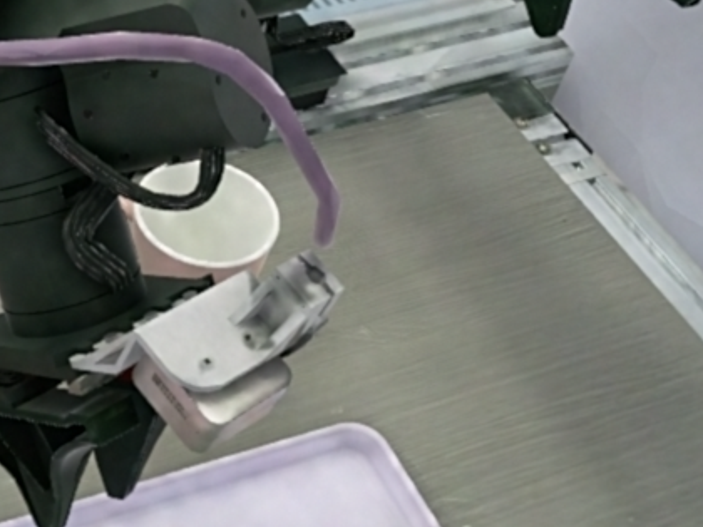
<question>What's the distance from my viewpoint to the point at (56, 251)?
(1) 0.562 metres
(2) 1.094 metres</question>
<answer>1</answer>
<question>Distance from the point at (39, 323) to the point at (476, 492)?
(1) 0.414 metres
(2) 0.903 metres
(3) 0.087 metres
(4) 0.190 metres</question>
<answer>1</answer>
<question>From where the camera stands, is the point at (39, 323) or the point at (439, 24) closer?
(1) the point at (439, 24)
(2) the point at (39, 323)</question>
<answer>2</answer>
<question>How far off is the point at (228, 82) from the point at (519, 27)?
(1) 0.769 metres
(2) 0.499 metres</question>
<answer>1</answer>
<question>the point at (228, 82) vs the point at (508, 380), which is further away
(1) the point at (228, 82)
(2) the point at (508, 380)</question>
<answer>2</answer>
<question>Guess how far the point at (476, 492) is from the lens.
(1) 0.920 metres
(2) 0.477 metres
(3) 1.774 metres
(4) 3.423 metres</question>
<answer>1</answer>
<question>Depth of the point at (519, 27) from the viewer?
(1) 1.268 metres
(2) 2.356 metres</question>
<answer>1</answer>
